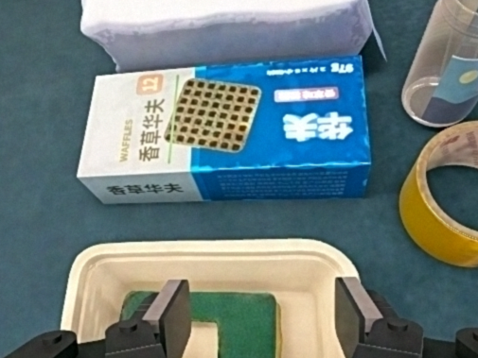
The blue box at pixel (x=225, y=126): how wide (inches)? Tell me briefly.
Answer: roughly 4.2 inches
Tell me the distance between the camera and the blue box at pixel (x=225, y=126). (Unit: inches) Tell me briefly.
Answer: Roughly 12.2 inches.
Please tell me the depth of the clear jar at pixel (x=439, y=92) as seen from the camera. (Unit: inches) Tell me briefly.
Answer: 11.9 inches, roughly.
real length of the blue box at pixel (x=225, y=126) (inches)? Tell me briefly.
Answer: 8.3 inches end to end.
